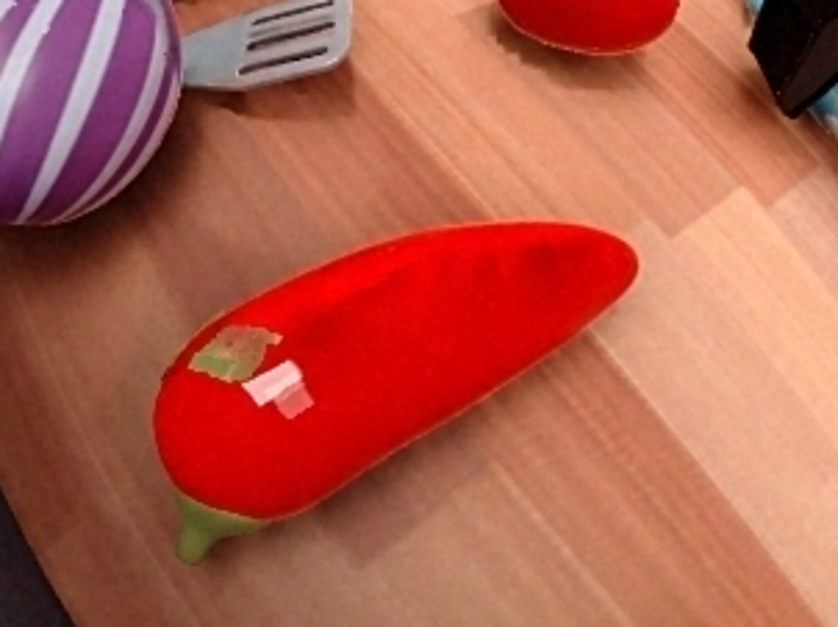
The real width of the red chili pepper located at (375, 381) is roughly 0.028m.
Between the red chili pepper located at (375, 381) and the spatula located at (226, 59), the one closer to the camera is the red chili pepper.
